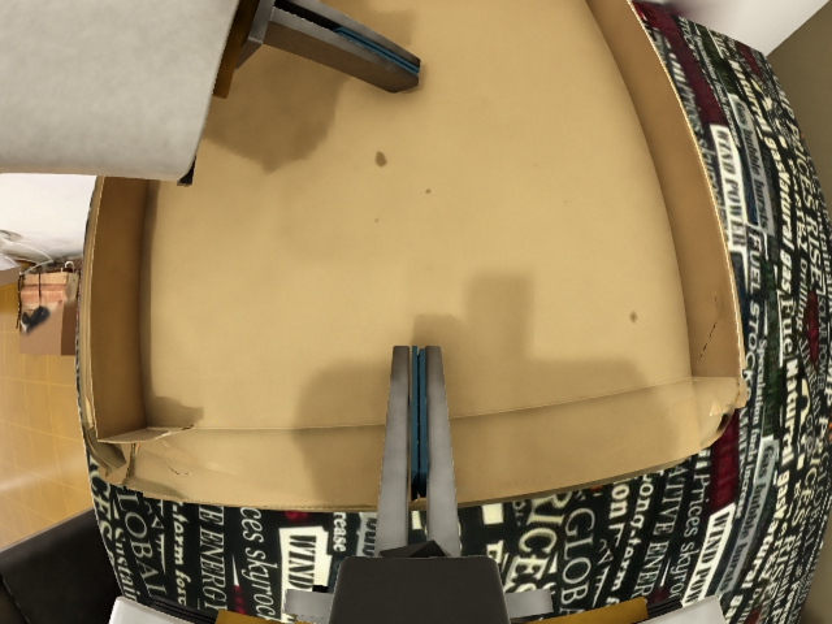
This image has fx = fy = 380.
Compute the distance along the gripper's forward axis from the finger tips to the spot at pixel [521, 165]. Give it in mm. Approximately 86 millimeters.
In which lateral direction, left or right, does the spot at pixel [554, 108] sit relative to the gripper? Right.
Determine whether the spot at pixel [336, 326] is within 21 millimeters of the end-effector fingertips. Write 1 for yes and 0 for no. 0
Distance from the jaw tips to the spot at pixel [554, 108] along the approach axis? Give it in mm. Approximately 115 millimeters.
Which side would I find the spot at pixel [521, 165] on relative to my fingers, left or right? Right.
